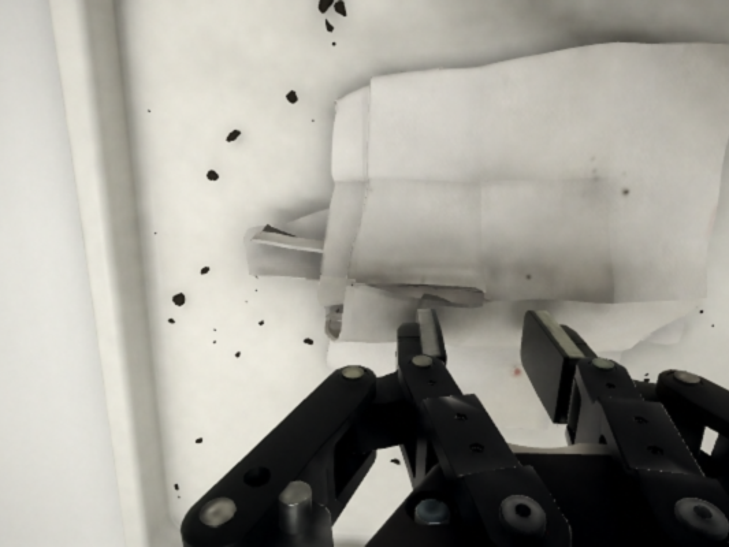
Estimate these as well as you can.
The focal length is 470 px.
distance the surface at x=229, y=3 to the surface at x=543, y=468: 0.202 meters.
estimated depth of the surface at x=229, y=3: 0.193 meters.
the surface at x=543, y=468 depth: 0.089 meters.
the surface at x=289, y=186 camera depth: 0.215 meters.
